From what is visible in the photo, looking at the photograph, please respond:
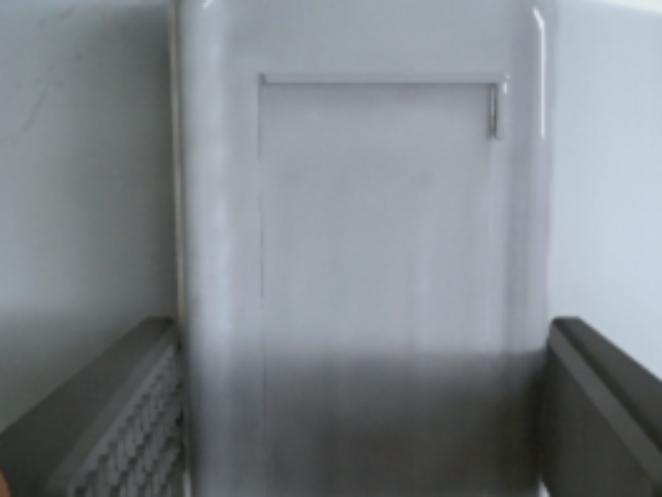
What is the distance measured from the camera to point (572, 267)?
0.177 metres

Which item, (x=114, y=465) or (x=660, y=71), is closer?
(x=114, y=465)

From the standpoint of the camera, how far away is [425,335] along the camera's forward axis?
13.3cm

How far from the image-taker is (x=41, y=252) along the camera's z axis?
18.0 cm

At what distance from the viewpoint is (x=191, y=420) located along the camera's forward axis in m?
0.136

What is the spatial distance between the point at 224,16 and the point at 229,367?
45 millimetres

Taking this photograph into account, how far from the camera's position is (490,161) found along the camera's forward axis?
12.9cm

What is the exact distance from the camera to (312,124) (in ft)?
0.424

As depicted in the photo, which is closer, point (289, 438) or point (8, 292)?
point (289, 438)

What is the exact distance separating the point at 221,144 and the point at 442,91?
0.029 m

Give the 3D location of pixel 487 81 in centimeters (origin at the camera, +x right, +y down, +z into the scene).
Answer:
(2.0, -2.1, 12.6)

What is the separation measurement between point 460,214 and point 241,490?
0.048 m

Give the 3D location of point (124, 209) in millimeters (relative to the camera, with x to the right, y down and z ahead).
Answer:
(-36, -7, 178)

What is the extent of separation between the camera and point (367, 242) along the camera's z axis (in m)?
0.131

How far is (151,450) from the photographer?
11.8cm

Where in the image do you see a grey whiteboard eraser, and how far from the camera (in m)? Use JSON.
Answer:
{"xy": [317, 277], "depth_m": 0.132}

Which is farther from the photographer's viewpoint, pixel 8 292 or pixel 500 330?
pixel 8 292
